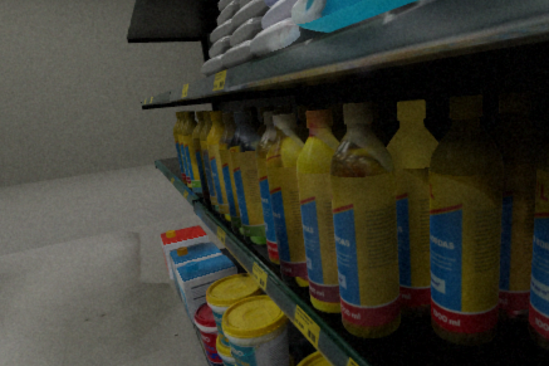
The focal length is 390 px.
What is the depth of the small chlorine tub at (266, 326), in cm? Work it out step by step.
Actual span: about 17.3 cm
Edges: (229, 350), (287, 329)
Span in pixels = sqrt((287 - 229)^2 + (350 - 329)^2) = 62 px
Distance from the camera = focal length * actual span / span in pixels = 390 * 17.3 / 62 = 108.8 cm
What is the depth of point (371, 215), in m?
0.444
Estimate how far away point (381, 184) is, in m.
0.439
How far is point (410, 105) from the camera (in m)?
0.470
